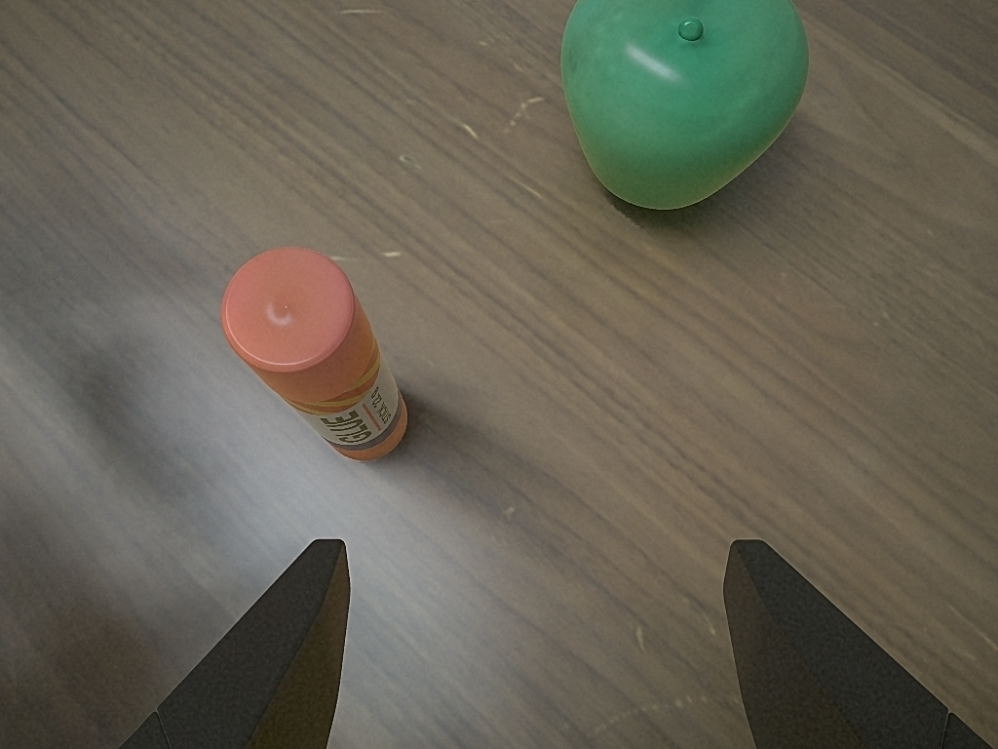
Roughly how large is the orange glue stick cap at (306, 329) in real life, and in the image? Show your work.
Actual size ≈ 3.5 cm
Opposite edges: (243, 266), (357, 380)
Size in the image = sqrt((357 - 243)^2 + (380 - 266)^2) = 161 px
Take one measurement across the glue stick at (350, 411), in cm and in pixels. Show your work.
Actual size ≈ 2.5 cm
Opposite edges: (318, 433), (395, 383)
Size in the image = sqrt((395 - 318)^2 + (433 - 383)^2) = 92 px
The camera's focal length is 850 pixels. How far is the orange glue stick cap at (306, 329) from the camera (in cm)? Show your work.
Depth = focal length * actual size / size in the image = 850 * 3.5 / 161 = 18.5 cm
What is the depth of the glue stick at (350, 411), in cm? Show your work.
Depth = focal length * actual size / size in the image = 850 * 2.5 / 92 = 23.1 cm
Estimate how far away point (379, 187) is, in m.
0.291
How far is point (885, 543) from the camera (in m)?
0.259
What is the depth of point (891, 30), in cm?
30.8
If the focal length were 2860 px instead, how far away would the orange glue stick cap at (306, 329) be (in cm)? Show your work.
Depth = focal length * actual size / size in the image = 2860 * 3.5 / 161 = 62.2 cm
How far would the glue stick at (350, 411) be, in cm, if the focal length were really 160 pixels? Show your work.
Depth = focal length * actual size / size in the image = 160 * 2.5 / 92 = 4.3 cm
